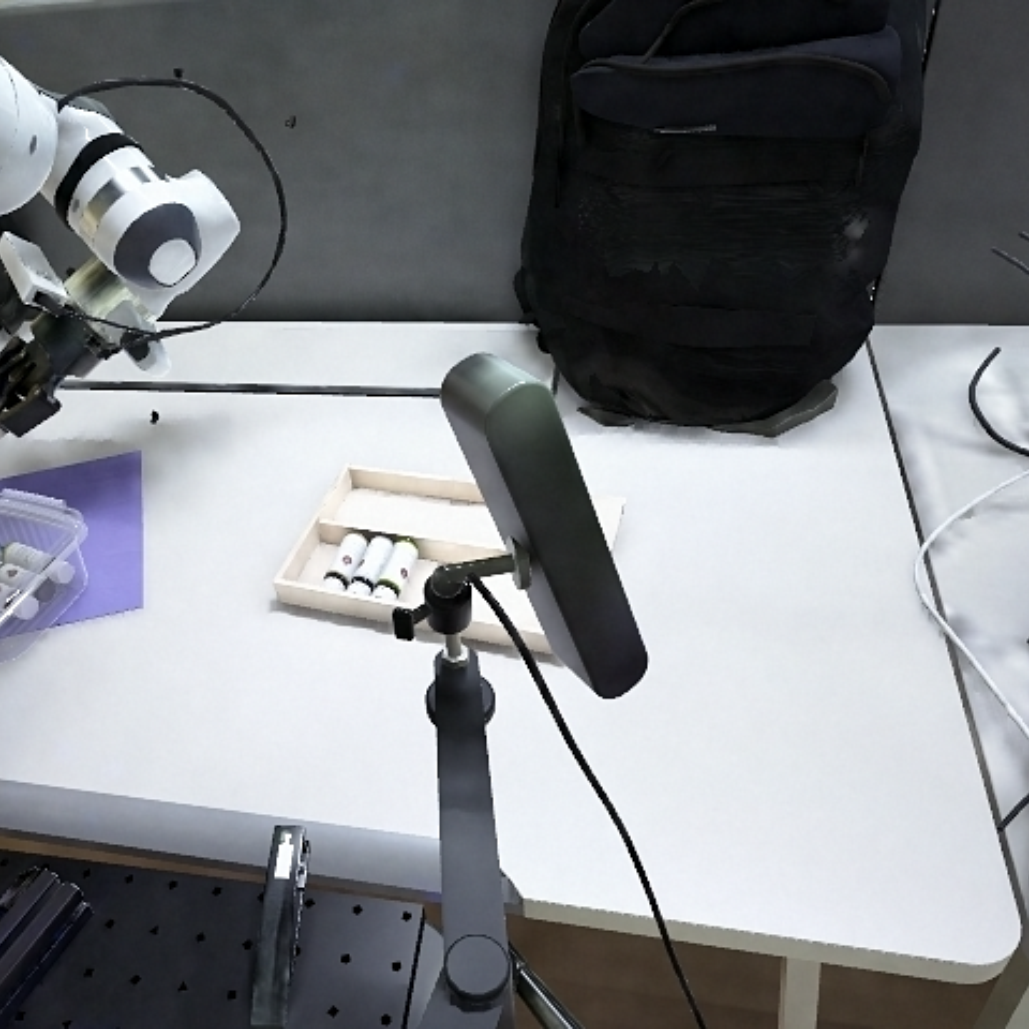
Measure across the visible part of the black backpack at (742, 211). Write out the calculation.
Physical span ≈ 35.8 cm
Endpoints: (529, 197), (895, 222)
Span in pixels = √((895 − 529)² + (222 − 197)²) = 367 px
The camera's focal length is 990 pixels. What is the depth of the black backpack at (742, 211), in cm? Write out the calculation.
Distance = focal length × physical span ÷ span in pixels = 990 × 35.8 ÷ 367 = 96.6 cm
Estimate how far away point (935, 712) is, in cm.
73.3
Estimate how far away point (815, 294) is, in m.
0.962
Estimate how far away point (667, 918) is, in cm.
63.8
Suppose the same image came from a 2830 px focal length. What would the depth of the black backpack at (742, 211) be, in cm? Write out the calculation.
Distance = focal length × physical span ÷ span in pixels = 2830 × 35.8 ÷ 367 = 276.1 cm
